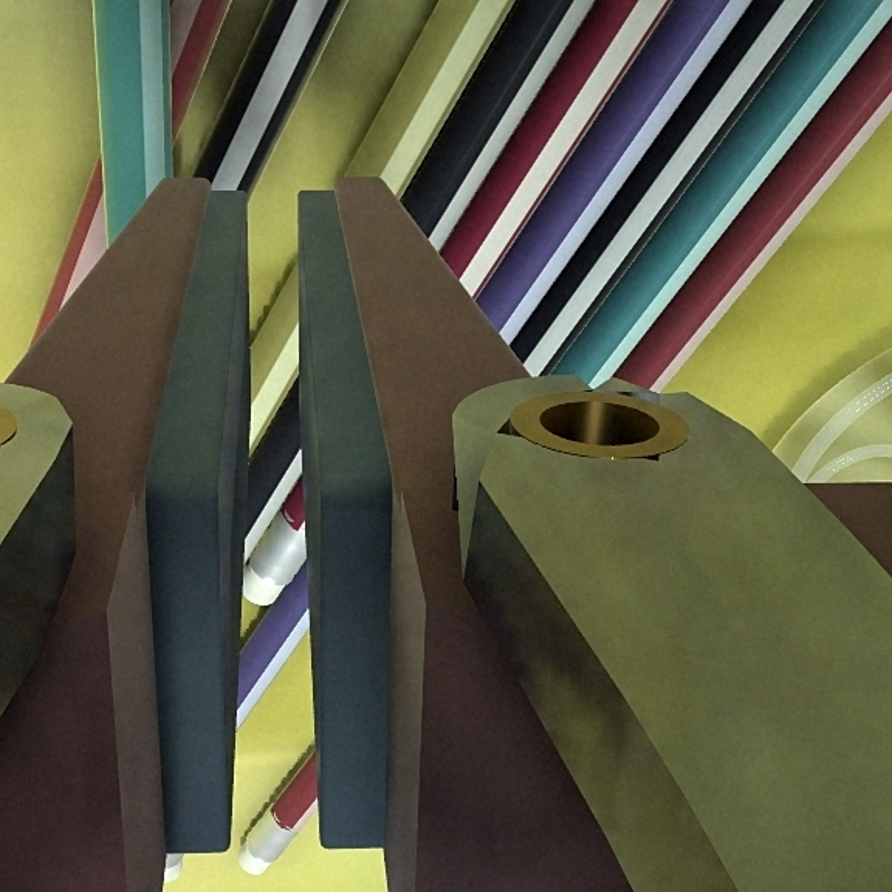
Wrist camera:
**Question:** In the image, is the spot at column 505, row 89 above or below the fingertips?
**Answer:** Above

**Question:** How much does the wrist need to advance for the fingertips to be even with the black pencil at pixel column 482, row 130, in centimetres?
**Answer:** 3.9 centimetres

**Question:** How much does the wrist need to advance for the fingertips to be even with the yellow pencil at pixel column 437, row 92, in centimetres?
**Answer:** 3.7 centimetres

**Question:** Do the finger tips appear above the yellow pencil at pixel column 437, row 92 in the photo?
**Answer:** No

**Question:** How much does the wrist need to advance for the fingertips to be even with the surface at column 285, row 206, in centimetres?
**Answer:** 4.9 centimetres

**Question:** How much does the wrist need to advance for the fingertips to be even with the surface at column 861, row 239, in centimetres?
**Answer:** 5.5 centimetres

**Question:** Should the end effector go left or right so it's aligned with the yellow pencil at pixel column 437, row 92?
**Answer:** Right

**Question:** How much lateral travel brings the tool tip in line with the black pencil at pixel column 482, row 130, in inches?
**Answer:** 0.9 inches to the right

